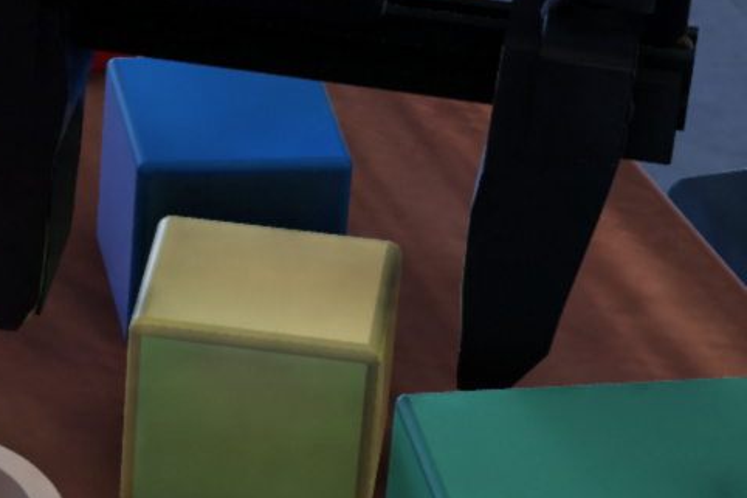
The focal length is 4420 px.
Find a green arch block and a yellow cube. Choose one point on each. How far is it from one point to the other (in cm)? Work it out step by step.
Green arch block: pixel (608, 463), depth ≈ 51.9 cm
Yellow cube: pixel (278, 387), depth ≈ 54.5 cm
Offset across the image ≈ 3.9 cm
Depth offset = 54.5 - 51.9 = 2.6 cm
Distance = sqrt(offset across the image^2 + depth offset^2) = sqrt(3.9^2 + 2.6^2) = 4.7 cm
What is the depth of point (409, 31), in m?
0.529
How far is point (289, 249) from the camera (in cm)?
56.1
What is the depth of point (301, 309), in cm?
54.8
